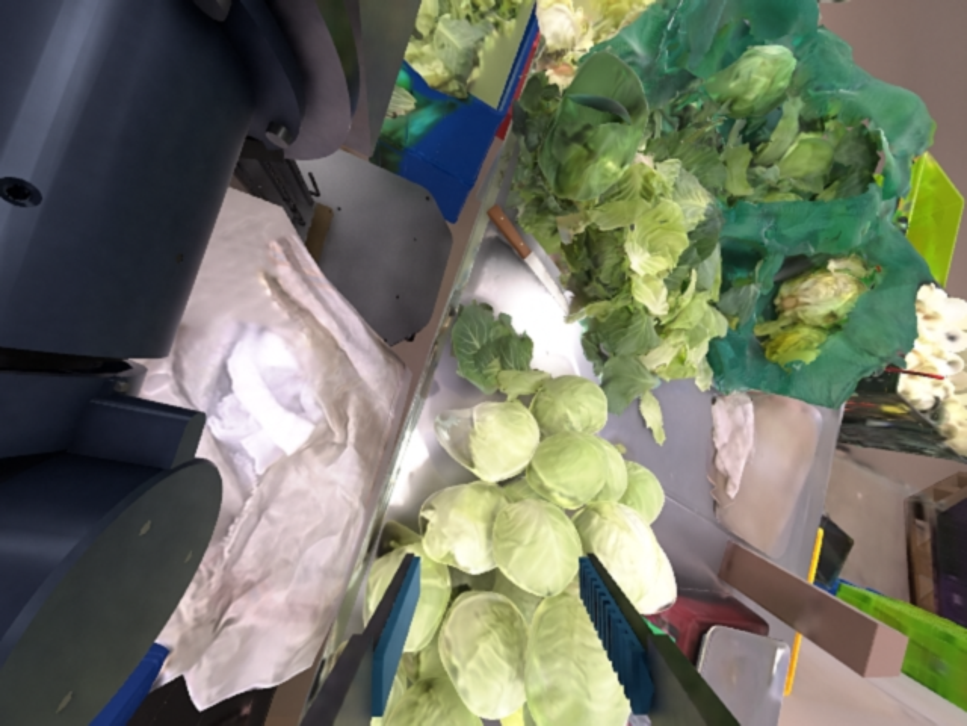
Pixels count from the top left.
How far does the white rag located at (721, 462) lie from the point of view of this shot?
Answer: Around 72.6 cm.
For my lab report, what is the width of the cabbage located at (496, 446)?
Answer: Around 14.2 cm.
